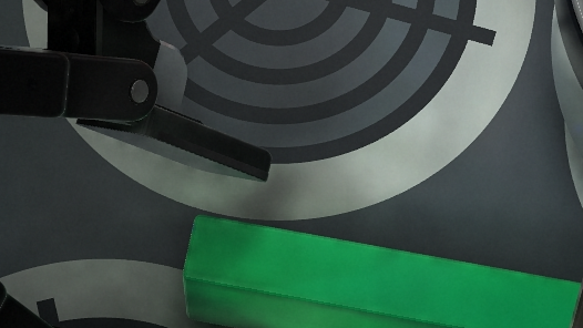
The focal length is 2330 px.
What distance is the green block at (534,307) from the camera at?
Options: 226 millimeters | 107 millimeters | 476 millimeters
476 millimeters
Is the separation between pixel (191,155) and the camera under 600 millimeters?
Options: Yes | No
Yes
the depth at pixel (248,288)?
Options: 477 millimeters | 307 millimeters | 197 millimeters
477 millimeters
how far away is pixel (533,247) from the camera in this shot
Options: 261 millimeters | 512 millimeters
512 millimeters
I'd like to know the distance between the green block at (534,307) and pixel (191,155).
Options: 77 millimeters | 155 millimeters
77 millimeters
